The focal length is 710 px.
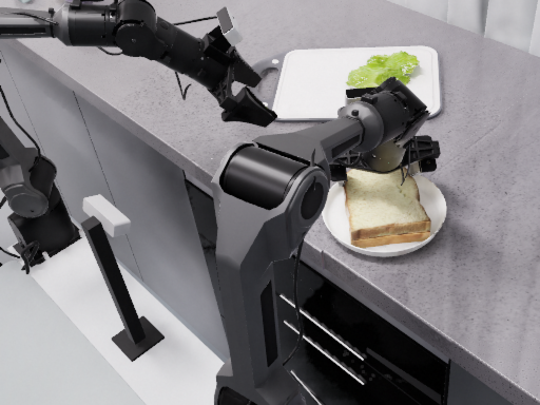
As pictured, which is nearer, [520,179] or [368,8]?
[520,179]

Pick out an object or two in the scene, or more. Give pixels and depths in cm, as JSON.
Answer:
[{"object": "bread slice", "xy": [419, 237], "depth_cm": 99.6}]

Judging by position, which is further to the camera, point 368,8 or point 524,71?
point 368,8

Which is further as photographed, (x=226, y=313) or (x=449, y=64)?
(x=449, y=64)

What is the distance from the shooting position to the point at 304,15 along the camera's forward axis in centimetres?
153.4

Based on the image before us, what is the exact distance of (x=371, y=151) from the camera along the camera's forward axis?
940 millimetres

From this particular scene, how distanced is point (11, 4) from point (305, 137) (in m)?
1.319

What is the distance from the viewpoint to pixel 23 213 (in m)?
1.147

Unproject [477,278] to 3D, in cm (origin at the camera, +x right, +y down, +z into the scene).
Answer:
(27.7, 10.2, 94.6)

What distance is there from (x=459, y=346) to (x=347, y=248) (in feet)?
0.715

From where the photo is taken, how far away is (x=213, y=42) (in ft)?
3.305

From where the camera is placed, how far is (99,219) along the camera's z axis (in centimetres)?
90.6

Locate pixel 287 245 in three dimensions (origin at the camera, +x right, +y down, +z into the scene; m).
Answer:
(0.016, 0.040, 0.657)

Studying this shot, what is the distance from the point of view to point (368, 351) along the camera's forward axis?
3.647 ft

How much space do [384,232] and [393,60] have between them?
44.9 centimetres

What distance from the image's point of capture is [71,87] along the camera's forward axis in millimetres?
1492

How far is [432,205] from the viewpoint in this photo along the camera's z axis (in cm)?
105.2

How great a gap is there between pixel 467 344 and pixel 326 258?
24.0 cm
